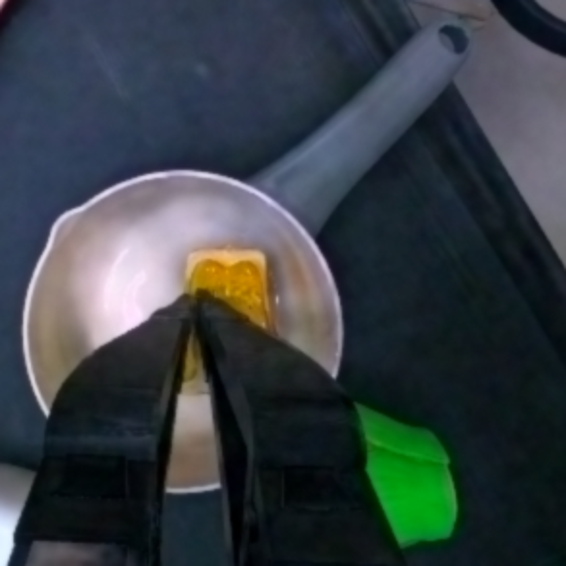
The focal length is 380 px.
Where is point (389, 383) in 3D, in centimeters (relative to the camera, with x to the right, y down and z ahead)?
(4.1, 3.5, 20.8)

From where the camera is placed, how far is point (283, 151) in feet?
0.526

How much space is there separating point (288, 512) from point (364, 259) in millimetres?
126

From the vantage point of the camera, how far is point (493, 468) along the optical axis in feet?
0.763

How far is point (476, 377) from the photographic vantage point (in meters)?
0.216

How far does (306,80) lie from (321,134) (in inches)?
1.47

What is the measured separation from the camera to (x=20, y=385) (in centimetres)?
17.2

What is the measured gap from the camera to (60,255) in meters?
0.136

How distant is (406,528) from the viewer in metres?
0.177

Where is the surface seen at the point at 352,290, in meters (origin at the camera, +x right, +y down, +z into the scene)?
(0.027, -0.003, 0.190)

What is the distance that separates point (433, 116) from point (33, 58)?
0.177 meters

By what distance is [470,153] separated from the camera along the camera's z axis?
0.180m

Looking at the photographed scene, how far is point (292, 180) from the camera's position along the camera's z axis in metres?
0.139

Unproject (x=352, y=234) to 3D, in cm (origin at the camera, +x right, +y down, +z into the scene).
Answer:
(2.8, -2.7, 18.0)

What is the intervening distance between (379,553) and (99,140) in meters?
0.147

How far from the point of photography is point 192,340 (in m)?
0.155
